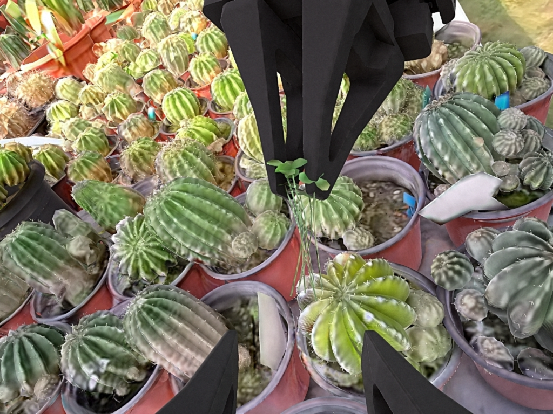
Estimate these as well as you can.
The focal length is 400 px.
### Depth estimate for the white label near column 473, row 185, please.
Roughly 295 mm.

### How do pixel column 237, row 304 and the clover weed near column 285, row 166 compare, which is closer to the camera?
The clover weed near column 285, row 166.

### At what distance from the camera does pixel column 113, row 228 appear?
Roughly 503 mm.

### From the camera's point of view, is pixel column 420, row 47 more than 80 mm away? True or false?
True.

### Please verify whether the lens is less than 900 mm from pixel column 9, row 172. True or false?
True.

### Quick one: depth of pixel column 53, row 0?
Roughly 1003 mm.

